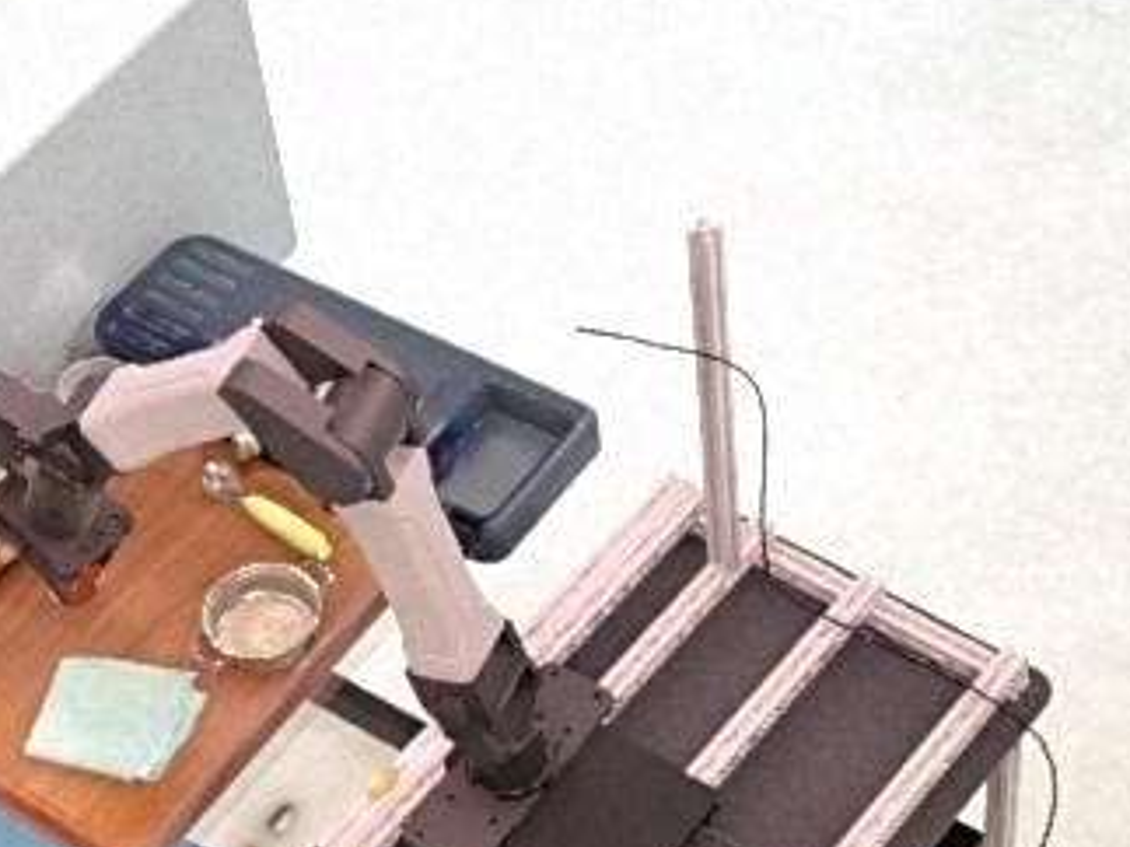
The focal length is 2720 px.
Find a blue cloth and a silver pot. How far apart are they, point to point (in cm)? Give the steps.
Blue cloth: pixel (155, 719), depth: about 221.5 cm
Silver pot: pixel (264, 600), depth: about 228.8 cm
Offset across the image: about 12.8 cm
Depth offset = 228.8 - 221.5 = 7.3 cm
Total distance = sqrt(offset across the image^2 + depth offset^2) = sqrt(12.8^2 + 7.3^2) = 14.7 cm
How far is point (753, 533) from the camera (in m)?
2.249
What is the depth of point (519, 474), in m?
2.317
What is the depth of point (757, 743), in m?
2.150
